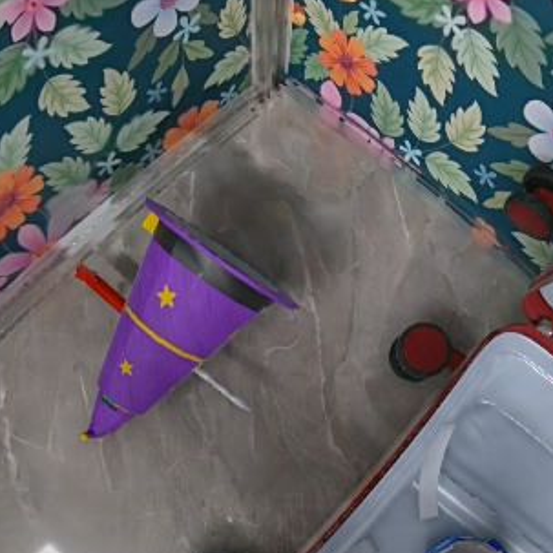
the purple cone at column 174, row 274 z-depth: 41.4 centimeters.
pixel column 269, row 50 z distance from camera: 59.9 centimeters.
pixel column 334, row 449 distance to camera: 48.7 centimeters.
